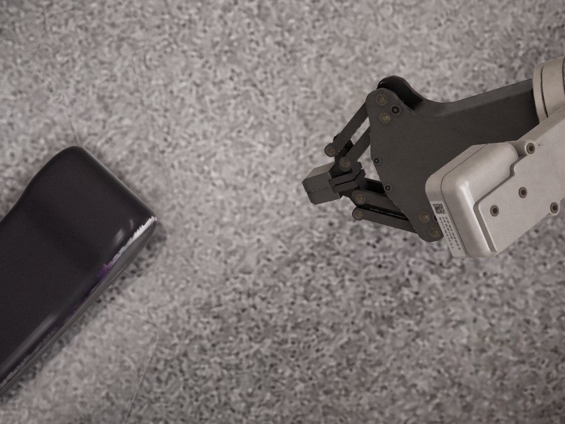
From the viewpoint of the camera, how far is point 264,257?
3.031 ft

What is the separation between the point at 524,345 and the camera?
0.907 m

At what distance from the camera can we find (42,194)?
0.881 m

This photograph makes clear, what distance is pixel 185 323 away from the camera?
0.918 metres

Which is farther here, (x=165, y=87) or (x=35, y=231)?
(x=165, y=87)

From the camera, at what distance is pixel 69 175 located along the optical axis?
0.880 metres

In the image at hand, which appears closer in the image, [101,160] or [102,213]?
[102,213]

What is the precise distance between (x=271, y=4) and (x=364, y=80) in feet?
0.268

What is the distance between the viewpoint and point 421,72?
0.942 metres

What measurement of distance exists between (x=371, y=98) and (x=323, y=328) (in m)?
0.210

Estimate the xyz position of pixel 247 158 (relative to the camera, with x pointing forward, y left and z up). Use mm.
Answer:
(936, 23, 35)

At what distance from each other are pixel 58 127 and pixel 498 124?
33.4 centimetres

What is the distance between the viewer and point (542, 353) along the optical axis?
0.906 metres

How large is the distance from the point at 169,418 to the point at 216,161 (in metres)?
0.170

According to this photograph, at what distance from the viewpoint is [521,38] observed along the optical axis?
3.096ft

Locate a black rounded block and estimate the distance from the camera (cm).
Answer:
[84, 237], 87.6 cm

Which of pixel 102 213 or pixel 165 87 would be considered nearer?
pixel 102 213

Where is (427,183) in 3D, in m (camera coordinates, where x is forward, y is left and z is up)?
(0.636, -0.065, 0.013)
